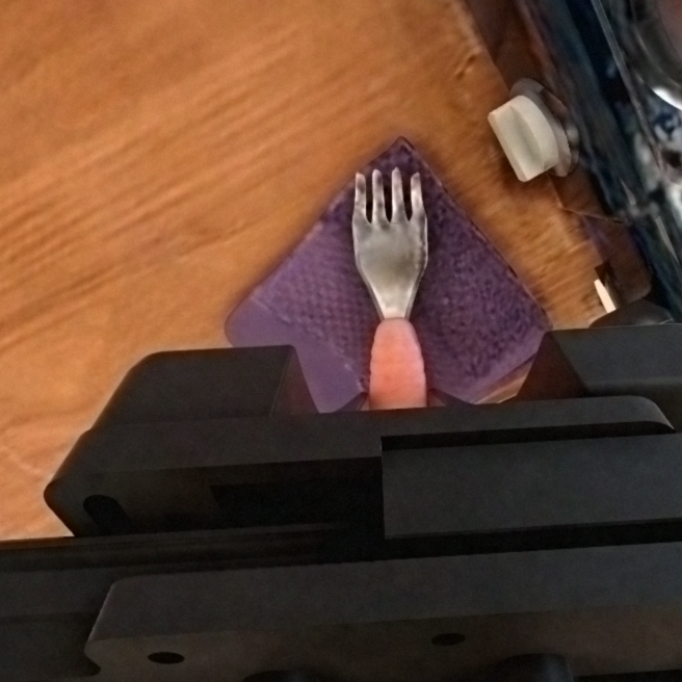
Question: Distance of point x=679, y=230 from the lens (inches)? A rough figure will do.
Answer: 5 in

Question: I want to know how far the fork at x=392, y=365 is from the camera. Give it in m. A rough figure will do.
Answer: 0.15 m

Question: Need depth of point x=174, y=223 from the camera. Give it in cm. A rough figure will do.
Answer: 17 cm

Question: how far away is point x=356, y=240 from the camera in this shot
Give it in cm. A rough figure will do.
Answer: 14 cm

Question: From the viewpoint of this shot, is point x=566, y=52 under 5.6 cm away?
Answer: nope

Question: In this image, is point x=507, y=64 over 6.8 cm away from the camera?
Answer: yep

